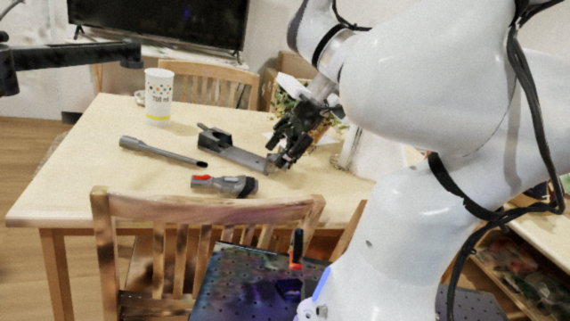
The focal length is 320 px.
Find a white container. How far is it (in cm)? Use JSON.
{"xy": [154, 81], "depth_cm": 101.8}
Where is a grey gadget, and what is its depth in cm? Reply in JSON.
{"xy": [239, 189], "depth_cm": 80.6}
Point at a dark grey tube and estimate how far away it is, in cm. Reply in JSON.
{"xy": [125, 142], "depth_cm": 90.5}
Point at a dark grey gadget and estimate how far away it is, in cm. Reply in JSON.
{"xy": [215, 139], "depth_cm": 97.8}
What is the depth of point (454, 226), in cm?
31.5
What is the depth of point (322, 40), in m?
0.608
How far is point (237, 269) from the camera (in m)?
0.564
